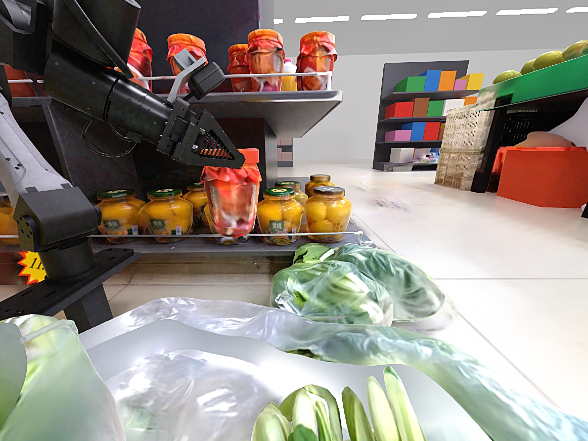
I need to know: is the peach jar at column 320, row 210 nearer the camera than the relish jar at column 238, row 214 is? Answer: nope
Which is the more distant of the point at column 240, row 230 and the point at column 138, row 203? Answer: the point at column 138, row 203
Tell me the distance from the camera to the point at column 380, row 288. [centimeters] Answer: about 35.4 cm
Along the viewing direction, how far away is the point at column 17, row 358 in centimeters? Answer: about 18.8 cm
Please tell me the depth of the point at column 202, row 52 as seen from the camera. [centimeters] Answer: about 49.5 cm
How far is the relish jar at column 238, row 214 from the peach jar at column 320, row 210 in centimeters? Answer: about 27.2 cm
